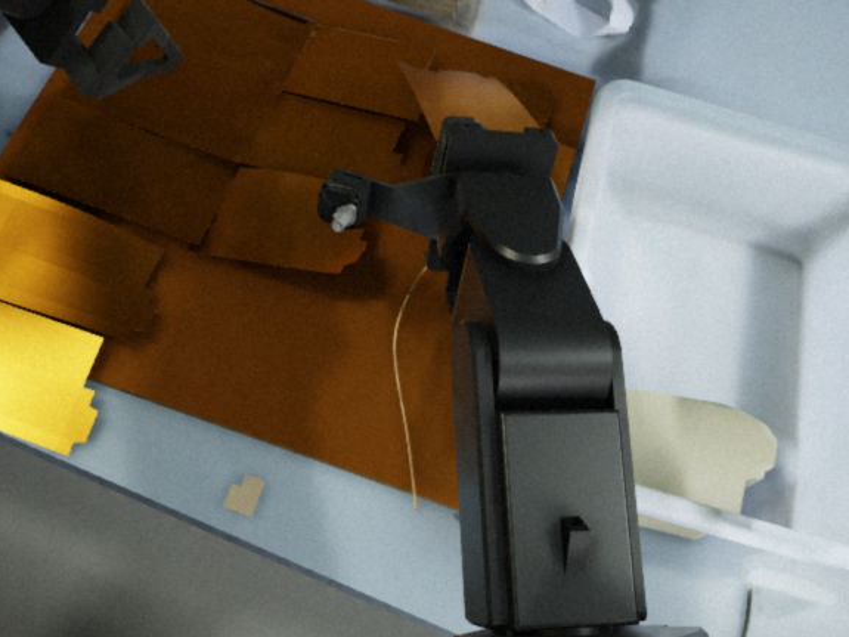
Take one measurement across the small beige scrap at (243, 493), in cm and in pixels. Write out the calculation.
Real span ≈ 2.6 cm
Endpoints: (236, 512), (251, 476)
Span in the image = √((251 − 236)² + (512 − 476)²) = 39 px
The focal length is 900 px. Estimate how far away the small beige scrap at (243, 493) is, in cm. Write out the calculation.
Distance from the camera = focal length × real span ÷ span in the image = 900 × 2.6 ÷ 39 = 60.0 cm
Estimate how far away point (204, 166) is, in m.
0.696
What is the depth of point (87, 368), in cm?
60.7
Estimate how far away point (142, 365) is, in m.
0.623
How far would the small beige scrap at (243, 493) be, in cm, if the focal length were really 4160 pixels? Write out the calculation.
Distance from the camera = focal length × real span ÷ span in the image = 4160 × 2.6 ÷ 39 = 277.3 cm
